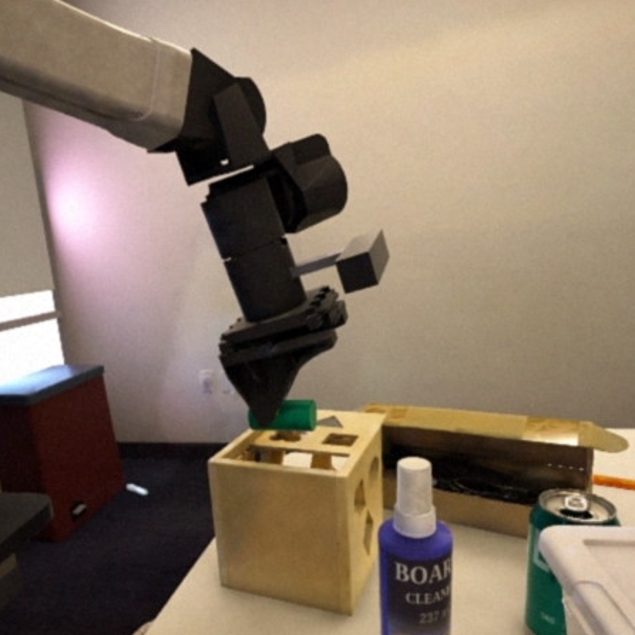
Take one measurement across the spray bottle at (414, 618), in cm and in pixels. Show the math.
True span ≈ 4.8 cm
Edge pixels: (380, 618), (451, 618)
Span in pixels = 451 - 380 = 71 px
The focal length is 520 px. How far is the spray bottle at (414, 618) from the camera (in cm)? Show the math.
Distance from the camera = focal length · true span / span in pixels = 520 · 4.8 / 71 = 35.2 cm
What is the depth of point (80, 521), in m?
2.226
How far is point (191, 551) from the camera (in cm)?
196.5
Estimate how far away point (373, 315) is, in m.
2.396
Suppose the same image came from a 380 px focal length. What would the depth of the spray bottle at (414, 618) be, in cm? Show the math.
Distance from the camera = focal length · true span / span in pixels = 380 · 4.8 / 71 = 25.7 cm
